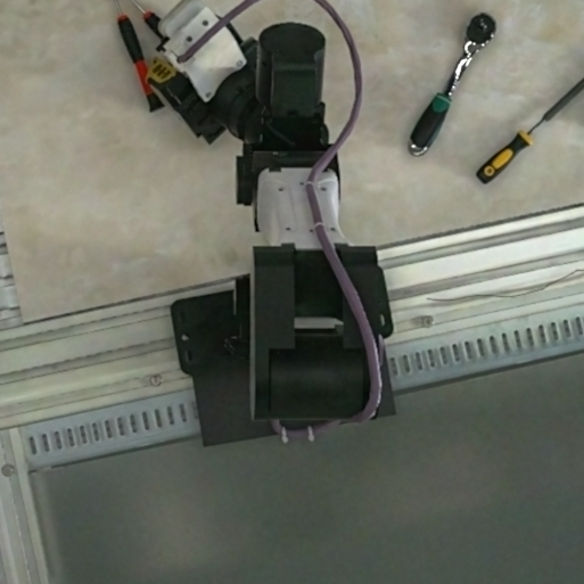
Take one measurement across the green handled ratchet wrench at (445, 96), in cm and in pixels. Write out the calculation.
Real span ~ 15.1 cm
Edges: (415, 156), (488, 13)
Span in pixels = sqrt((488 - 415)**2 + (156 - 13)**2) = 161 px
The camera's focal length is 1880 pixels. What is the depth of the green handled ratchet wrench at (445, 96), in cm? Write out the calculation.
Distance from the camera = focal length * real span / span in pixels = 1880 * 15.1 / 161 = 176.3 cm
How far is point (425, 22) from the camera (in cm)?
176.4
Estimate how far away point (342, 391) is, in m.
1.334
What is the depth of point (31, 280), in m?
1.744
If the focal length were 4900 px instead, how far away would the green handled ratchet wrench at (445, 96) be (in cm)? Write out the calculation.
Distance from the camera = focal length * real span / span in pixels = 4900 * 15.1 / 161 = 459.6 cm
